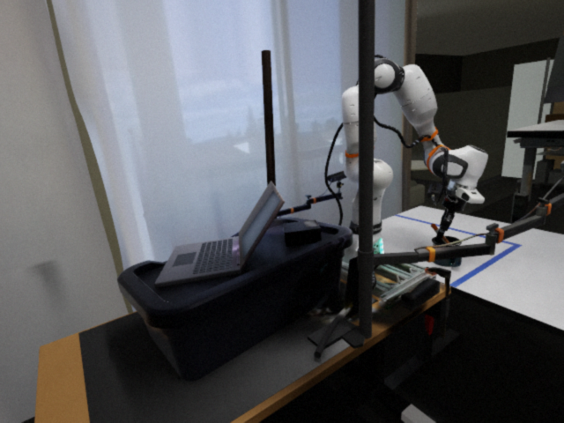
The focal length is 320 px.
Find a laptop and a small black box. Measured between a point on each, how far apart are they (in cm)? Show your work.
Laptop: at (184, 258), depth ~ 98.2 cm
Small black box: at (297, 233), depth ~ 100.7 cm
Gap across the image ~ 35.8 cm
Depth gap = 100.7 - 98.2 = 2.5 cm
Straight-line distance = sqrt(gap across the image**2 + depth gap**2) = sqrt(35.8**2 + 2.5**2) = 35.9 cm
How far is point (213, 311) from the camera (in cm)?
71.1
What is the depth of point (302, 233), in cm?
100.8
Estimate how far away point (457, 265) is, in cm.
119.3
